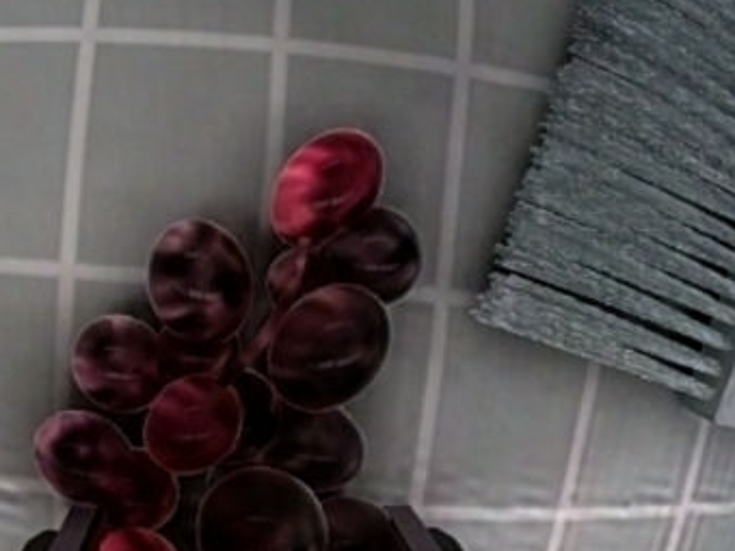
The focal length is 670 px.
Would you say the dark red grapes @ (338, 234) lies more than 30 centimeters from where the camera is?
No
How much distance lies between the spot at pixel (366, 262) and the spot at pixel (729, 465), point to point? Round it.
12 centimeters
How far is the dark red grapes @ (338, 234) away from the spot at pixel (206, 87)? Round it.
4 centimeters
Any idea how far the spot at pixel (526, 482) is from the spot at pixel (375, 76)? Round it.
9 centimeters
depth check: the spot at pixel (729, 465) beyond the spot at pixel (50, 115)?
Yes
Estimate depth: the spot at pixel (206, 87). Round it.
13 centimeters
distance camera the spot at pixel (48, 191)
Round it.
12 centimeters
